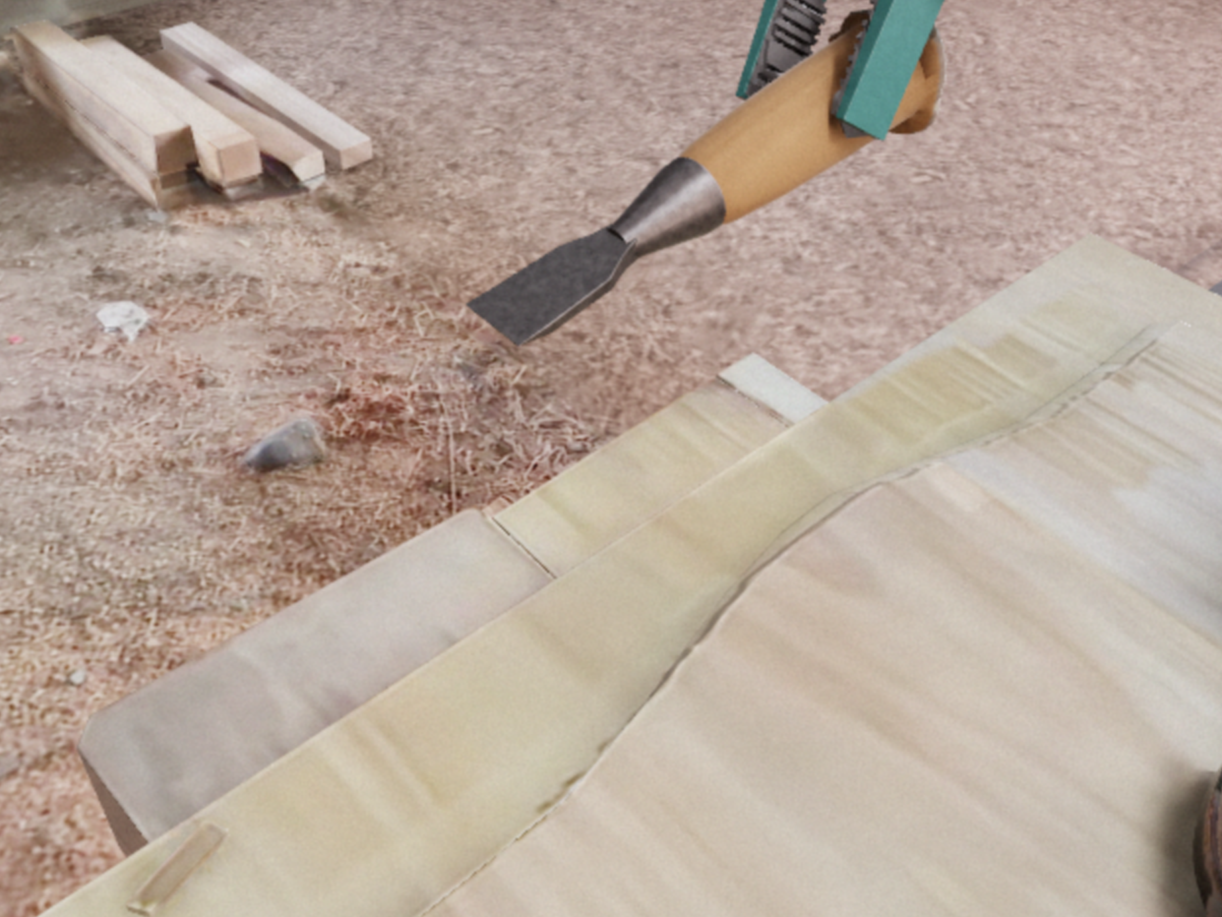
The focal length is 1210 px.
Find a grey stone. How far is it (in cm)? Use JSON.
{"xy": [302, 435], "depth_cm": 149.4}
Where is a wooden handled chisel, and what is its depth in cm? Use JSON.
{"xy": [754, 132], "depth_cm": 40.5}
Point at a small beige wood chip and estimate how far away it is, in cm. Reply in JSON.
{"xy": [213, 841], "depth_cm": 31.0}
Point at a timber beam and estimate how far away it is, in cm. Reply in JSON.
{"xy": [138, 182], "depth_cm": 194.5}
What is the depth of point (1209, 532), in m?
0.400
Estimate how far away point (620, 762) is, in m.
0.326
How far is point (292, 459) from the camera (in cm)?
147.3
